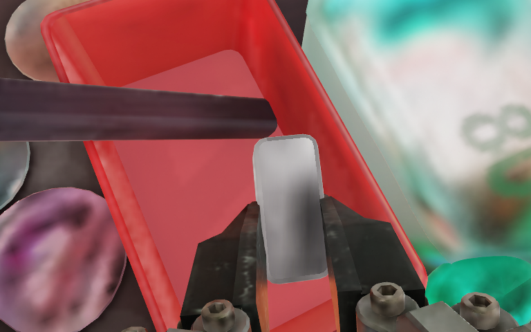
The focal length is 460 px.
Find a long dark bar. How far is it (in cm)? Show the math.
Location: (198, 120)
Opposite edges: (138, 88), (138, 140)
Size in the image = 140 − 88 = 52 px
Physical size ≈ 1.9 cm
Distance = focal length × physical size / size in the image = 460 × 1.9 / 52 = 16.8 cm
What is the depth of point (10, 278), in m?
0.19
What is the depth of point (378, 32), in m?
0.18
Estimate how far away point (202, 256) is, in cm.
9.9
